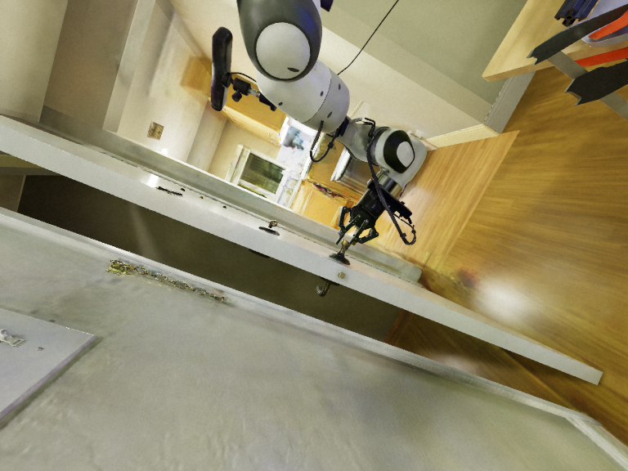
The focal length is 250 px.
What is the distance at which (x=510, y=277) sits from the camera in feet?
3.844

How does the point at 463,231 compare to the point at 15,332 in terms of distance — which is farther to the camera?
the point at 463,231

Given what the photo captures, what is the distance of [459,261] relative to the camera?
59.04 inches

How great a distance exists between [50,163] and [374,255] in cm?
156.2

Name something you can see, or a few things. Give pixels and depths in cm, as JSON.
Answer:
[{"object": "door chain link", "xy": [222, 299], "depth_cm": 49.3}]

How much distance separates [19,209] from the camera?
140.5 cm

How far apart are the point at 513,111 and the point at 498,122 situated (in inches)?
4.39

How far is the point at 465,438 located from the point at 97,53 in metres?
2.077

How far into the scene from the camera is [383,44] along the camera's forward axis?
1416mm

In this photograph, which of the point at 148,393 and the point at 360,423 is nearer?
the point at 148,393

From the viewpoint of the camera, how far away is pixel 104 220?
1.467 m

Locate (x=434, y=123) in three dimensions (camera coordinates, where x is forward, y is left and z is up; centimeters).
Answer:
(185.8, -90.2, 84.1)

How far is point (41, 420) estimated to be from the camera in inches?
8.75

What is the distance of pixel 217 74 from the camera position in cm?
51.1

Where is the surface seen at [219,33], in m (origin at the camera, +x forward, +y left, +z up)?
(0.447, 0.170, 0.363)

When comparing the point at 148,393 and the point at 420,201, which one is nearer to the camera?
the point at 148,393

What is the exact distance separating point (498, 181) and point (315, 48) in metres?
1.579

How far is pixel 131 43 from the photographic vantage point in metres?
1.316
